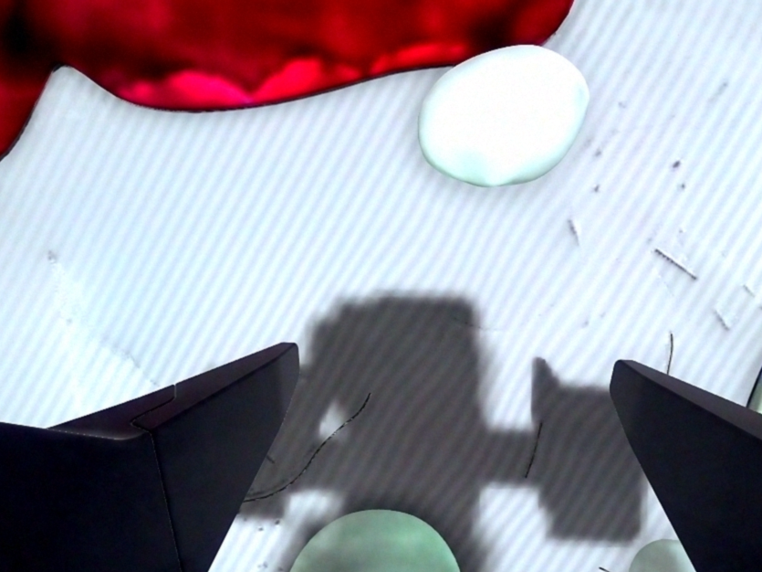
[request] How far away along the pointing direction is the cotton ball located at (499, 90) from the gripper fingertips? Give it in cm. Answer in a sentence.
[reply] The cotton ball located at (499, 90) lies ahead of the gripper tips, along the gripper axis, by 5.5 cm.
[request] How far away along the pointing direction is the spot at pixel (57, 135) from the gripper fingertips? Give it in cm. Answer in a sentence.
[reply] The spot at pixel (57, 135) lies ahead of the gripper tips, along the gripper axis, by 9.0 cm.
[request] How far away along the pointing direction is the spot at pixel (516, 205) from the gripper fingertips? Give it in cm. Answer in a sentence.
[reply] The spot at pixel (516, 205) lies ahead of the gripper tips, along the gripper axis, by 8.3 cm.
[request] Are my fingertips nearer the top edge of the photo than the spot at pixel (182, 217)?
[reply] No.
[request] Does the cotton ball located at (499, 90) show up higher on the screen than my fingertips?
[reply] Yes.
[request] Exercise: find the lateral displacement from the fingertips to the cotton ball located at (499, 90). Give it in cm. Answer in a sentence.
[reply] To line the gripper up with the cotton ball located at (499, 90), it needs to move 1.6 cm right.
